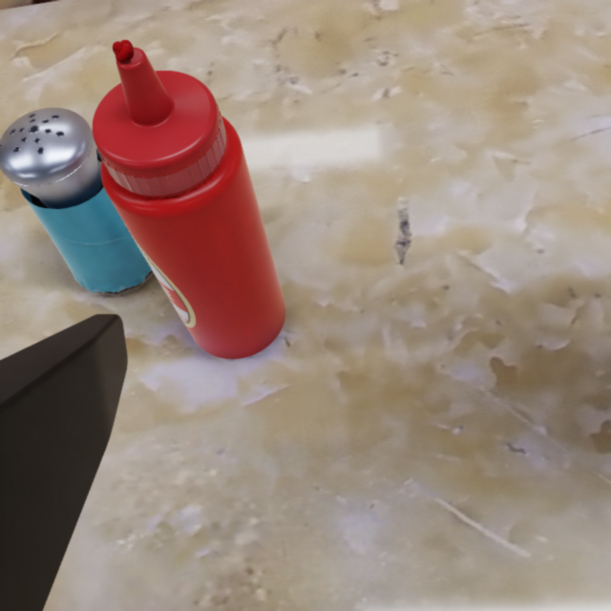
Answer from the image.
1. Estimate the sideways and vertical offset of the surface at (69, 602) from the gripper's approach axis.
left: 10.5 cm, down: 16.1 cm
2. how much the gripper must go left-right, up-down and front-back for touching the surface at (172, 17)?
left: 9.8 cm, up: 3.7 cm, forward: 35.7 cm
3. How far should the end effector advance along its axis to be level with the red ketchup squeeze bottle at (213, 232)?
around 10.2 cm
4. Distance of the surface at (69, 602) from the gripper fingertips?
around 20.7 cm
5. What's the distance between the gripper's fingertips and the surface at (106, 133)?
around 11.7 cm
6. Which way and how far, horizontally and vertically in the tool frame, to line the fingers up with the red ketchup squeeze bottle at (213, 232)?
left: 4.2 cm, down: 1.7 cm
